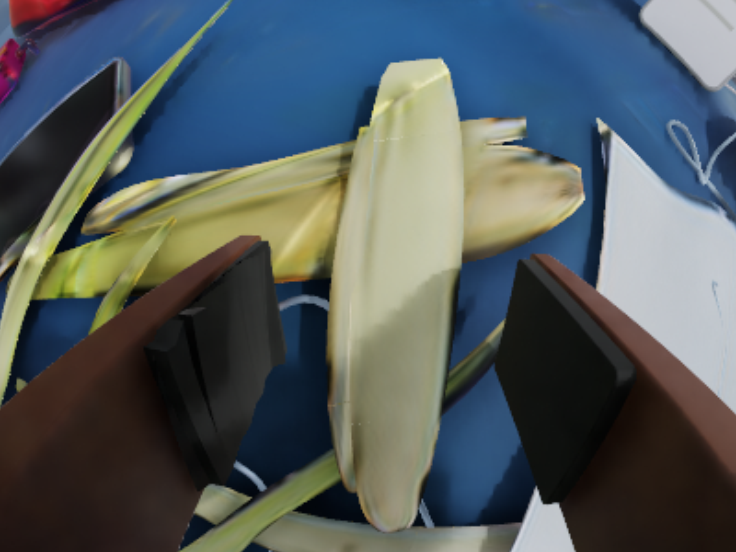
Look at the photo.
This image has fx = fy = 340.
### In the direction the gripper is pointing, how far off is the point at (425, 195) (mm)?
approx. 30 millimeters

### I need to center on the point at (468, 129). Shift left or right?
right

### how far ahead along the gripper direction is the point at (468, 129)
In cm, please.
approx. 5.7 centimeters

